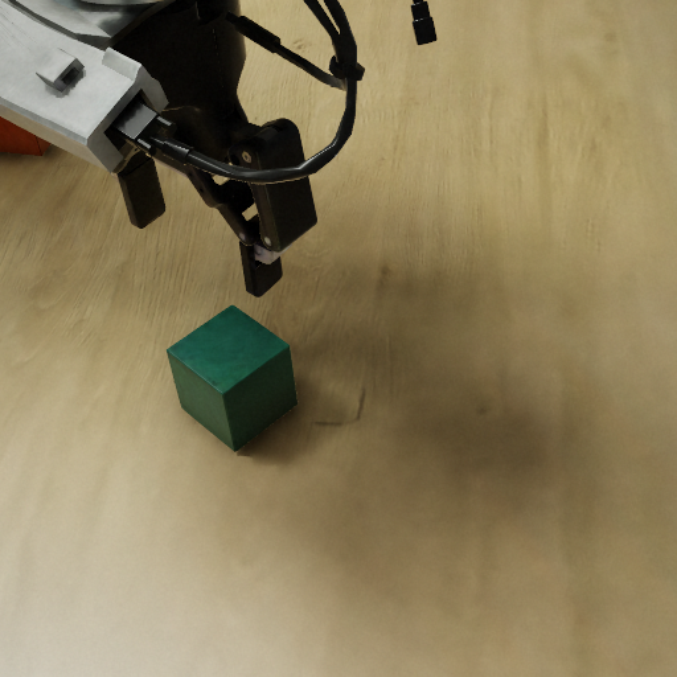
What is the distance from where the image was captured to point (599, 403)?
0.619 meters

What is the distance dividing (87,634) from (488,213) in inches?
15.42

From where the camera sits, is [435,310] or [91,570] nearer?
[91,570]

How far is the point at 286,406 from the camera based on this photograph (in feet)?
2.042

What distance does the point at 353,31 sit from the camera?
0.934m

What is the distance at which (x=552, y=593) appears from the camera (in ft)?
1.751

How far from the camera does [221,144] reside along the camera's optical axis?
0.497 metres

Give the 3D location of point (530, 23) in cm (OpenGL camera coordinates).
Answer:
(16.7, 27.3, -92.6)

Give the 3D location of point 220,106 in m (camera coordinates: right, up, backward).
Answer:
(-0.054, 0.106, -0.489)

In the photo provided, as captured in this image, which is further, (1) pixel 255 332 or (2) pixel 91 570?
(1) pixel 255 332

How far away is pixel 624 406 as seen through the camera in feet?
2.022

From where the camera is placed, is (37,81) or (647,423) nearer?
(37,81)

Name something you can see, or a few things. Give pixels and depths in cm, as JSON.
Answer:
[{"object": "green block", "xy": [237, 368], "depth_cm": 58.5}]

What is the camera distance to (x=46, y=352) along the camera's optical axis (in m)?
0.675

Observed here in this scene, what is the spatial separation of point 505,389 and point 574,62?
36.8cm

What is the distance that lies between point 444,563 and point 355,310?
19.6 cm

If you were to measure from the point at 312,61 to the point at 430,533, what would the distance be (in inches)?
19.01

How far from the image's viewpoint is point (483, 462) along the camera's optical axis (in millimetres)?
594
